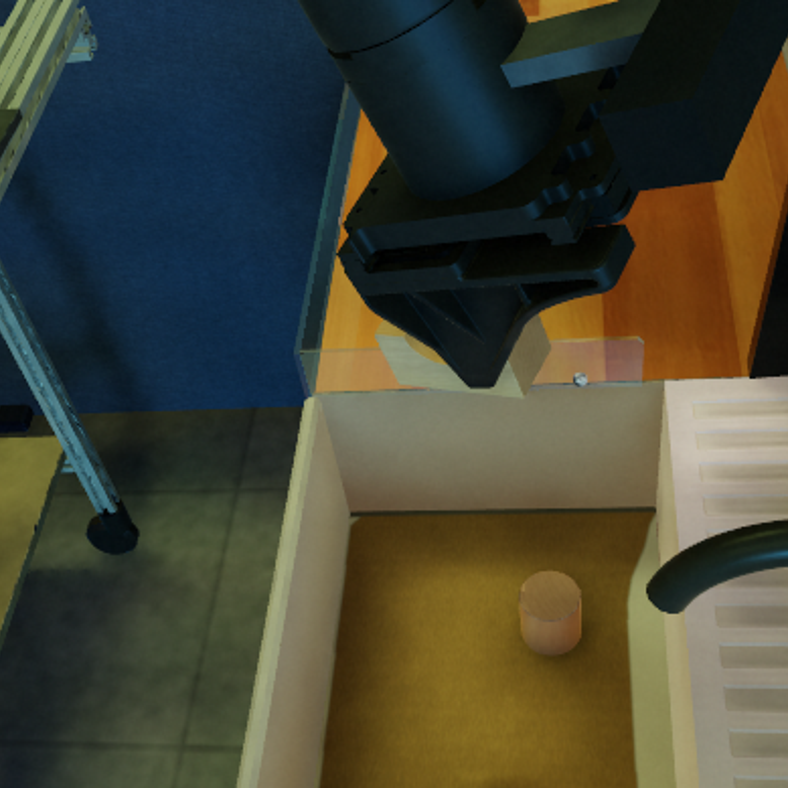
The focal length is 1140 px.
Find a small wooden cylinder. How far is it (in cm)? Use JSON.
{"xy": [547, 592], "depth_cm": 53.1}
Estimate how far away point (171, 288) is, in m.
1.190
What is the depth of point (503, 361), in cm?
43.2
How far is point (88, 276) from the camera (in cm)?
119.0
